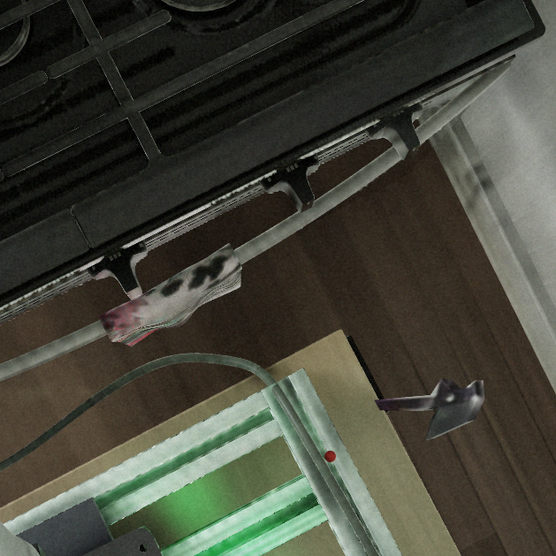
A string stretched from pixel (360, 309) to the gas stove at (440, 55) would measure 1.0 meters.
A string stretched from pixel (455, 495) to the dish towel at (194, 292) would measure 0.9 meters.
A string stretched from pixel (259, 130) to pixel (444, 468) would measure 1.0 meters.
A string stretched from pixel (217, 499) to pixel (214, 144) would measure 0.3 meters.
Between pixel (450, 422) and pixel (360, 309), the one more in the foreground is pixel (450, 422).
